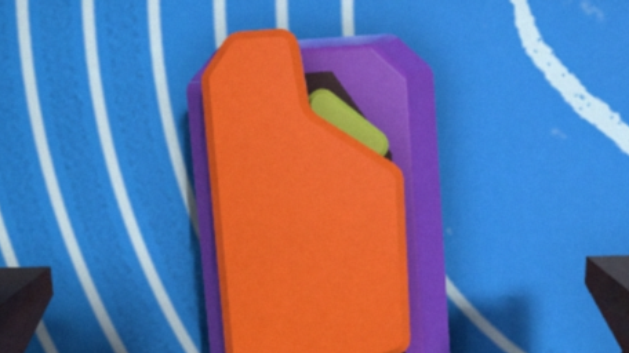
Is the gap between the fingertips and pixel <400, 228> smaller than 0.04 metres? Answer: yes
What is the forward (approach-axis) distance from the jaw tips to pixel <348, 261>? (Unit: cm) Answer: Approx. 1.2 centimetres.
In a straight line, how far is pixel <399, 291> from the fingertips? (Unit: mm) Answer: My estimate: 15 millimetres.
